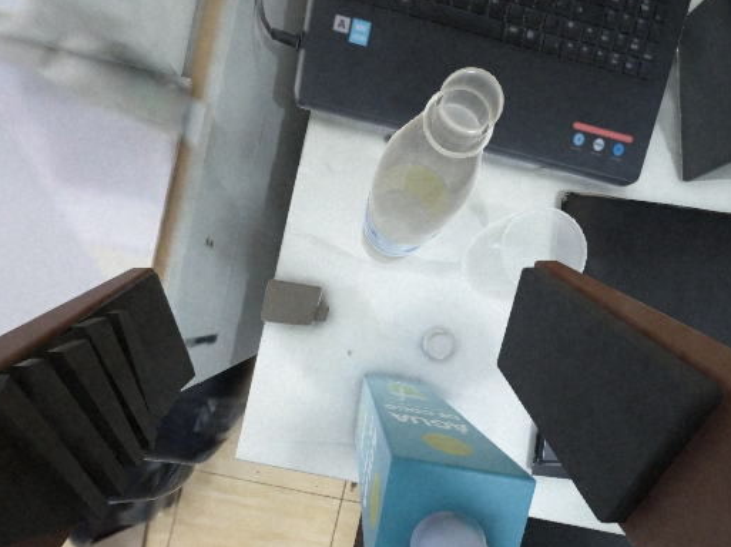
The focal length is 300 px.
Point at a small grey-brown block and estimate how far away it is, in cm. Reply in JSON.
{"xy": [282, 304], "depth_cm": 33.2}
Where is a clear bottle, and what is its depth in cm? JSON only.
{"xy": [441, 137], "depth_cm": 13.1}
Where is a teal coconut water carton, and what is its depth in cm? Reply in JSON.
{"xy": [396, 490], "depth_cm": 15.0}
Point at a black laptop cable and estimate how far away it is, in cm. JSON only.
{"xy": [291, 42], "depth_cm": 31.6}
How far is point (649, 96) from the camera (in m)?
0.33
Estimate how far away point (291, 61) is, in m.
0.47
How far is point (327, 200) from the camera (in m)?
0.35
